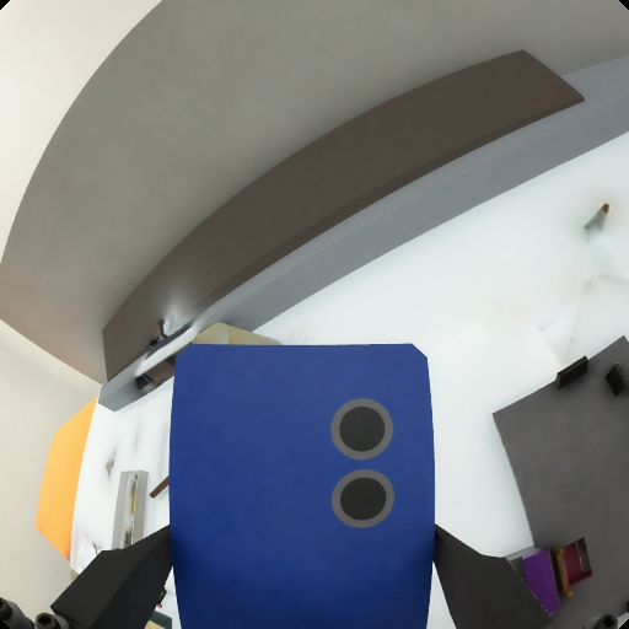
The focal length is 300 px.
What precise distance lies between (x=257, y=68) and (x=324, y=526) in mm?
465

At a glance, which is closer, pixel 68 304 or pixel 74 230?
pixel 74 230

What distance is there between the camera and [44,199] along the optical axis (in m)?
0.369

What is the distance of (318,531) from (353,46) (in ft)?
1.585

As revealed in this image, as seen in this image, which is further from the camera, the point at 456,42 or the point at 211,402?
the point at 456,42

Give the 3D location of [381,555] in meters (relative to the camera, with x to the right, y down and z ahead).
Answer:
(0.020, 0.073, 0.070)

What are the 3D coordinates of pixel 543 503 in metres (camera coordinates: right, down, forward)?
(0.149, 0.123, 0.128)

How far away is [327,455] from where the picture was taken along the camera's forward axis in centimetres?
8.3

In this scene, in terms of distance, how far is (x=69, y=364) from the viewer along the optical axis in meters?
0.717

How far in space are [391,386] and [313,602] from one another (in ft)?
0.250

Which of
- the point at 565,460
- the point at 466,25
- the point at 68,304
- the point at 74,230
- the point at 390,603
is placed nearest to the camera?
the point at 390,603

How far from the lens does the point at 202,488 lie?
0.078 m

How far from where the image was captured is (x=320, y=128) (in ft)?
1.254

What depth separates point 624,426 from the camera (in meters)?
0.115

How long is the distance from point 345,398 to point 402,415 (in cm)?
1.9

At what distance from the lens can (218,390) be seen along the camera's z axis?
90 mm

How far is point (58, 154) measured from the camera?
0.322 m
